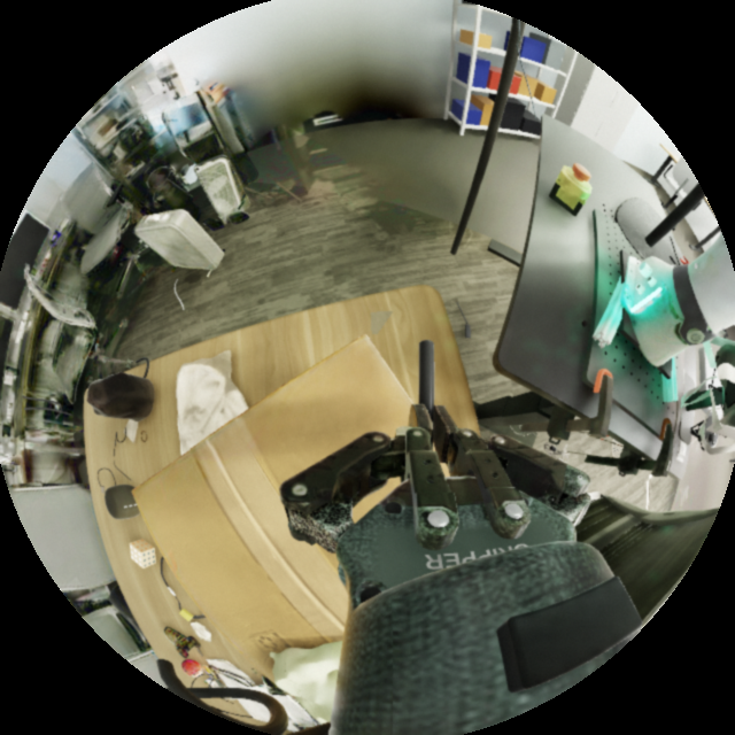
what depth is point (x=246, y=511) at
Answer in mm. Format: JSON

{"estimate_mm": 199}

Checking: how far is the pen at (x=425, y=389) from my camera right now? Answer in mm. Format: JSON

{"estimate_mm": 168}

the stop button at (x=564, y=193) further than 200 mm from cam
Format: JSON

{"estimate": true}

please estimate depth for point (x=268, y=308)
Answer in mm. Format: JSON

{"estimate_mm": 1333}

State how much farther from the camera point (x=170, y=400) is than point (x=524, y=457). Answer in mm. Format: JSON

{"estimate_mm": 405}

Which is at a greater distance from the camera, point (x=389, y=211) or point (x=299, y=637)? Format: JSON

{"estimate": "point (x=389, y=211)"}

